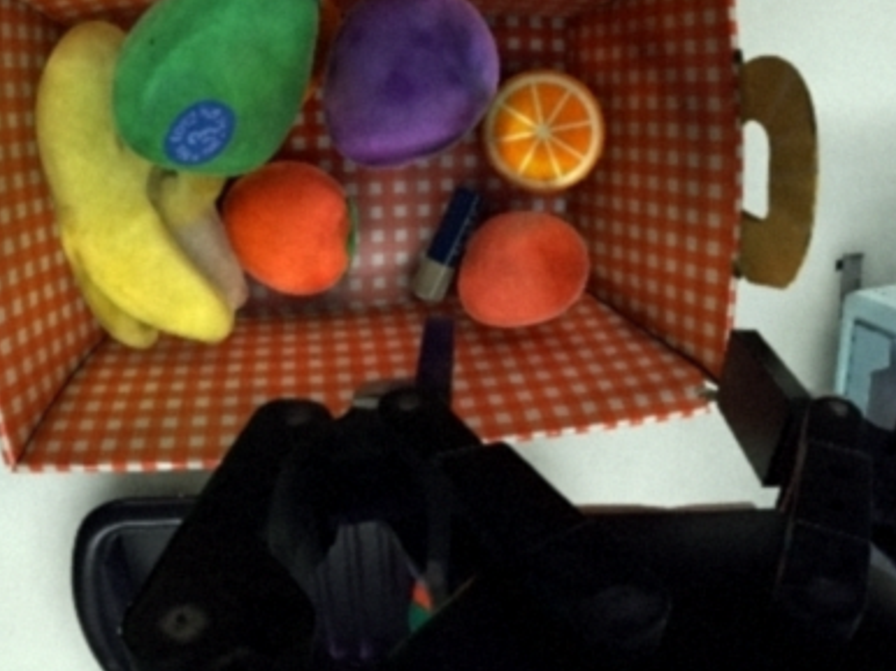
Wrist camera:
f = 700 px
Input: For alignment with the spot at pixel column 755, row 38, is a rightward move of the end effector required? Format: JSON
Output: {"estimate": true}
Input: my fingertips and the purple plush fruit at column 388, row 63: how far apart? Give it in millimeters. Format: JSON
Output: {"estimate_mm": 114}
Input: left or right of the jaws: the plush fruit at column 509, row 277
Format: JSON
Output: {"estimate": "left"}
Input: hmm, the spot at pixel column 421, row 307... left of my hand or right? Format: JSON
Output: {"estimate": "left"}
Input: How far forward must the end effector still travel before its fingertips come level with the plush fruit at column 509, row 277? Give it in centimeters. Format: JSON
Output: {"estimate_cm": 8.1}
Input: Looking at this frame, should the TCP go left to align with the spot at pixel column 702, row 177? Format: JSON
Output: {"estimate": false}
